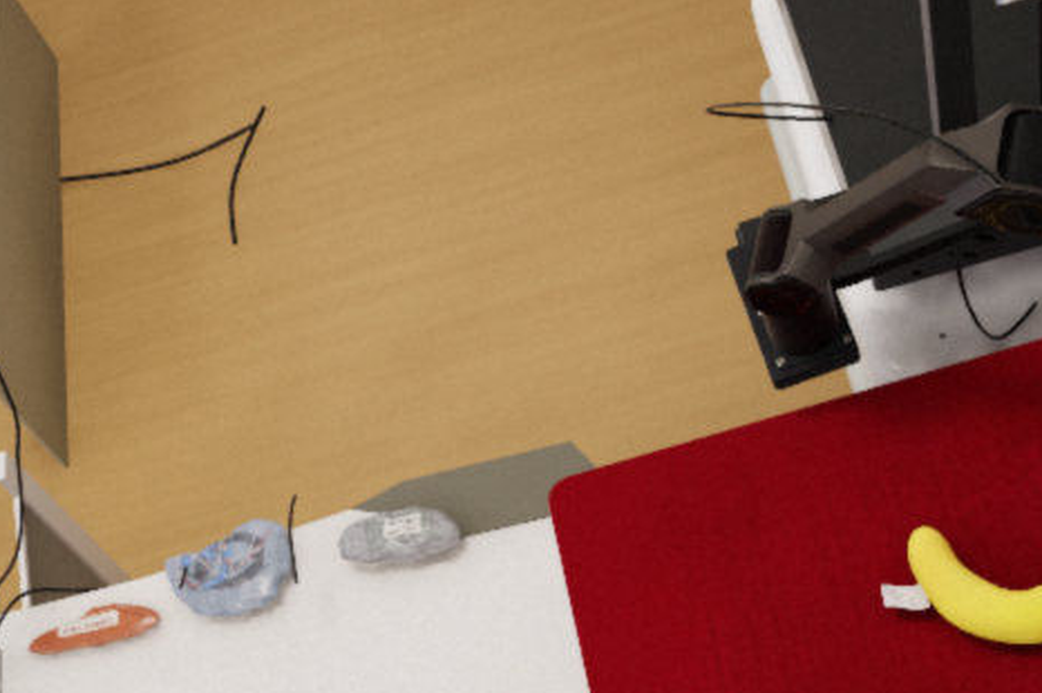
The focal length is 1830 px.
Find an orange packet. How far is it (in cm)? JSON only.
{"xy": [101, 633], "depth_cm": 246.6}
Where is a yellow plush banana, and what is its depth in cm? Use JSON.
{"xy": [1040, 620], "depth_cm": 167.1}
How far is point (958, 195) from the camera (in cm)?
155.9
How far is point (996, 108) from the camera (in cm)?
199.6
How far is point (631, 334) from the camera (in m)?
2.933
